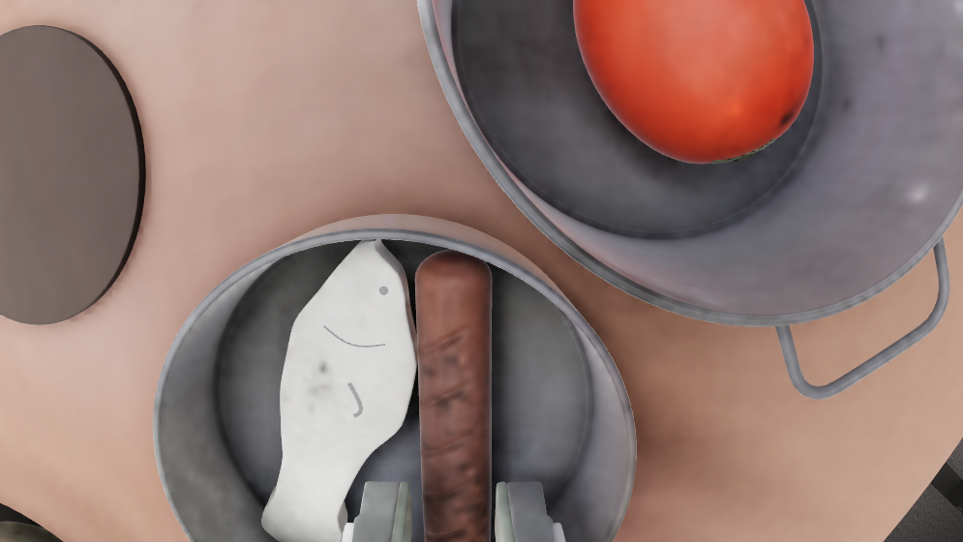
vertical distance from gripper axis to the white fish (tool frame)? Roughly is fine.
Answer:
3 centimetres up
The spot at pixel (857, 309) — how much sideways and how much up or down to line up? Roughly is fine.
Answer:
14 centimetres right / 5 centimetres up
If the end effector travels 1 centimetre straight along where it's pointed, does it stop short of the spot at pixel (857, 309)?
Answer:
yes
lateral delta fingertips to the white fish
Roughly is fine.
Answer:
3 centimetres left
